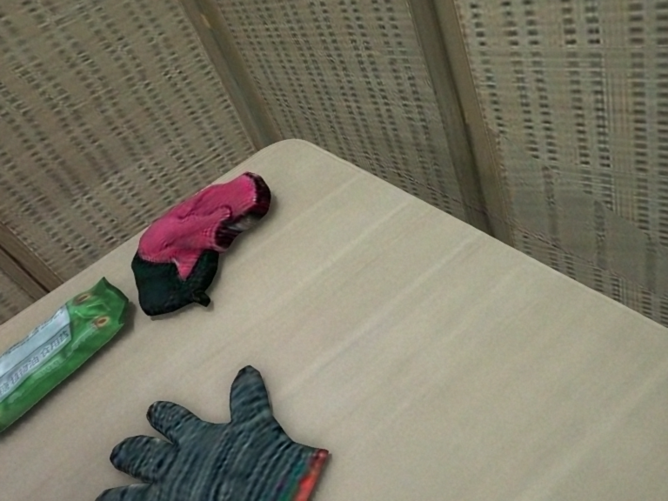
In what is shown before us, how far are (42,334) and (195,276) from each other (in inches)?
6.66

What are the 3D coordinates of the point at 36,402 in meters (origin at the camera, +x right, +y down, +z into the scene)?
(-0.286, 0.146, 0.525)

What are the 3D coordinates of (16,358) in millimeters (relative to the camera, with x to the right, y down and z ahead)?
(-316, 108, 544)

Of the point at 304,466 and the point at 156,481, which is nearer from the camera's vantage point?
the point at 304,466

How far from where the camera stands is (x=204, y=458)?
0.404 metres

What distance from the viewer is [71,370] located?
53.2 centimetres

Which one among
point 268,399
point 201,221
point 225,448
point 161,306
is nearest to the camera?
point 225,448

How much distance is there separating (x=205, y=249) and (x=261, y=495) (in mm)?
285

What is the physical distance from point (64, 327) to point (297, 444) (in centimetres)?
30.6

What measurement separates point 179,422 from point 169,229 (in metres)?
0.243

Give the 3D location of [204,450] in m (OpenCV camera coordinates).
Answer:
(-0.097, 0.150, 0.409)

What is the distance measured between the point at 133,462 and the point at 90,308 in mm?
202

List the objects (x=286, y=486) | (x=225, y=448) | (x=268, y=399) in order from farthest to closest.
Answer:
1. (x=268, y=399)
2. (x=225, y=448)
3. (x=286, y=486)

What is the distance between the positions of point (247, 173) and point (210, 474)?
1.164 feet

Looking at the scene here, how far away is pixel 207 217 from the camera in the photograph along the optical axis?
1.959 ft

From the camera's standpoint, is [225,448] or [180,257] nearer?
[225,448]

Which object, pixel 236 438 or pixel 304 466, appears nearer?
pixel 304 466

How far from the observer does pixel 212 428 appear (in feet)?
1.384

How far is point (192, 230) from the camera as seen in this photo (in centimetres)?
58.9

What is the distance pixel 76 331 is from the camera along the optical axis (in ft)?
1.781

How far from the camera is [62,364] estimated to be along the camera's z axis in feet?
1.725

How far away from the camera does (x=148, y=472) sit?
41.4 cm

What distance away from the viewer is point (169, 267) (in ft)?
1.902
